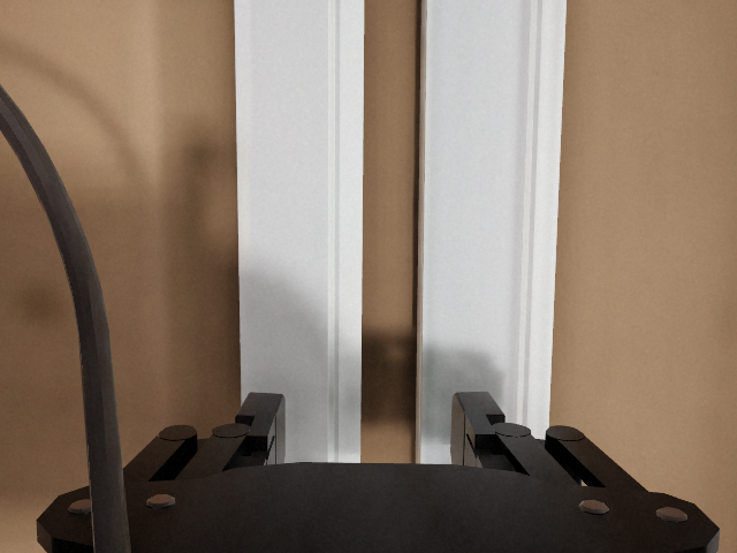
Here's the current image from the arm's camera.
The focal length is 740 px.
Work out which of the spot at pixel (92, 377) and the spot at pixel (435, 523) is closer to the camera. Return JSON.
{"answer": "spot at pixel (92, 377)"}
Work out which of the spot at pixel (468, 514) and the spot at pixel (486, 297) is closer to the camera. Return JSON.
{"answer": "spot at pixel (468, 514)"}
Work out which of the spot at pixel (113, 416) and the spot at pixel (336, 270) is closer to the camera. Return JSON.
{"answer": "spot at pixel (113, 416)"}
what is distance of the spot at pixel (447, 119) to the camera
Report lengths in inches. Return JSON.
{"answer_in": 7.0}
